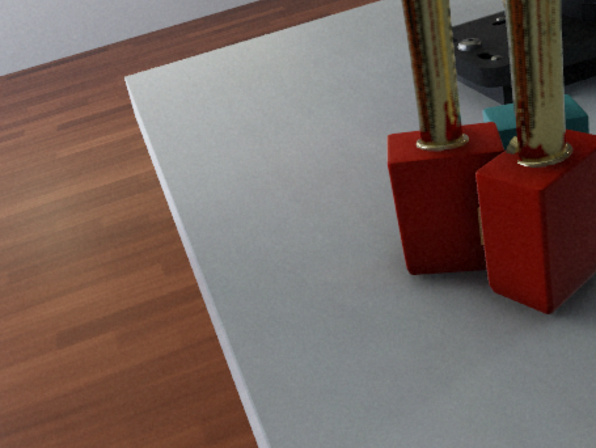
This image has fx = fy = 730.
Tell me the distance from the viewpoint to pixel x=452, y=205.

Pixel x=452, y=205 sits about 24 centimetres away.

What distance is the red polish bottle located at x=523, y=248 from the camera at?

The depth is 22 centimetres.

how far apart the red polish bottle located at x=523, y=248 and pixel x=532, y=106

About 4 centimetres apart.

